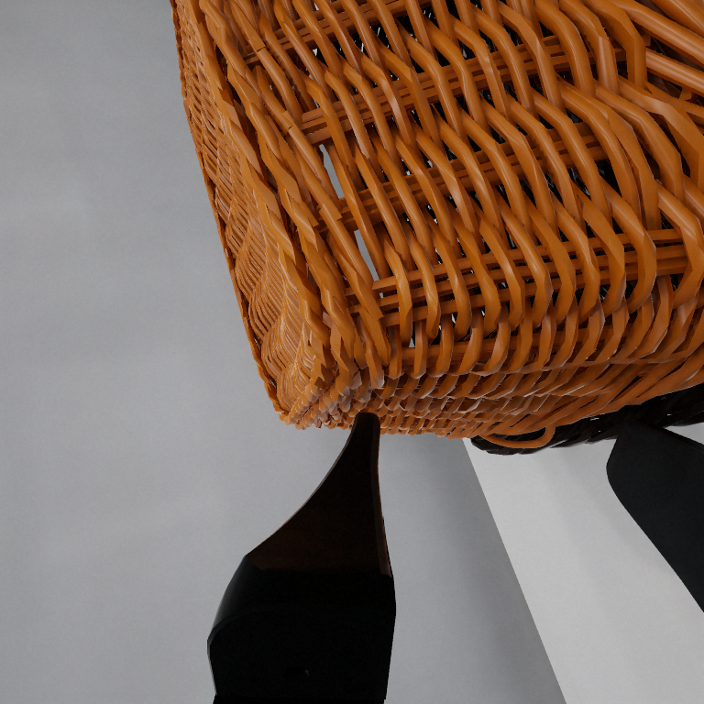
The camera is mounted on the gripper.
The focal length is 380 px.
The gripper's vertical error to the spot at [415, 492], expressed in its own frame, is 20.0 centimetres down.
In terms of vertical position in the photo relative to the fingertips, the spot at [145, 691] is further down.
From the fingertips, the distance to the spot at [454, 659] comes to 31.6 centimetres.
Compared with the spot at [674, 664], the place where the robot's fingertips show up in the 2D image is higher.
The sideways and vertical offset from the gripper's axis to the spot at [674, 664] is 14.7 centimetres right and 18.9 centimetres down.
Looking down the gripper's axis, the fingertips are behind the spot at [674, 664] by 3.6 centimetres.
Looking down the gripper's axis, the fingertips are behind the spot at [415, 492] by 18.4 centimetres.
